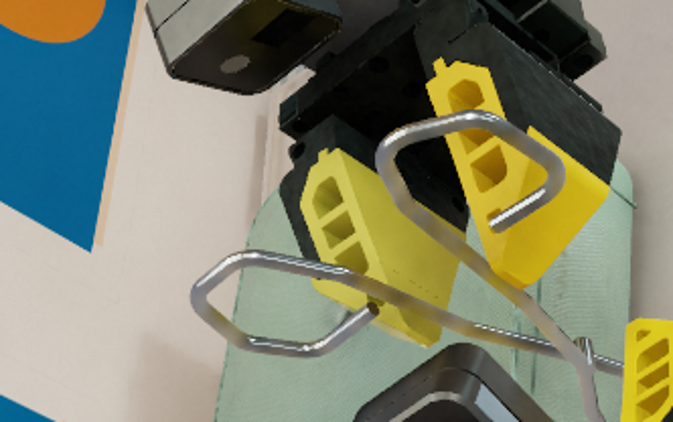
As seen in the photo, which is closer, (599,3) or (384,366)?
(384,366)

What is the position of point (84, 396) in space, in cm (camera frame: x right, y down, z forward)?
(-15.8, 11.6, 92.9)

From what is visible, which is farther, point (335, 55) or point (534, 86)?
point (335, 55)

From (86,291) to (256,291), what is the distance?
0.495ft

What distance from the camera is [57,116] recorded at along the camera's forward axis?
102.2cm

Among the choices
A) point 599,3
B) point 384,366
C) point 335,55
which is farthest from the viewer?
point 599,3

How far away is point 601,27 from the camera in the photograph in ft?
3.017

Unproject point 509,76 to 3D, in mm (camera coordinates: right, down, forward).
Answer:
(47, -37, 411)

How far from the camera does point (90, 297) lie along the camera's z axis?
970 millimetres

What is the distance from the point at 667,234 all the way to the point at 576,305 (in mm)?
84

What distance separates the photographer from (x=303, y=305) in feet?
2.717

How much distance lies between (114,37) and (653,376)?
2.541 feet

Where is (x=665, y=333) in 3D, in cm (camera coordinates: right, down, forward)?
(8.8, 3.3, 39.9)

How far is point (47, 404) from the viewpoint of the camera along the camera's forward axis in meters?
0.904

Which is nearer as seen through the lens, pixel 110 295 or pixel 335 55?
pixel 335 55

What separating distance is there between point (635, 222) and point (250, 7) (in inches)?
17.89

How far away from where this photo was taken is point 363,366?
76.2 cm

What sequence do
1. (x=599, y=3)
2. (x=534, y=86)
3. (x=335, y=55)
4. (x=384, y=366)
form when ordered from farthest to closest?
(x=599, y=3) → (x=384, y=366) → (x=335, y=55) → (x=534, y=86)

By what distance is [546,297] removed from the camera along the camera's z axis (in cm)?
72.7

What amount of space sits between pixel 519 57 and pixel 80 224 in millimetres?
617

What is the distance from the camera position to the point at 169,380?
3.252 feet

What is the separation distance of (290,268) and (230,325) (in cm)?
3.1

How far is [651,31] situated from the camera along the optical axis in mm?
883
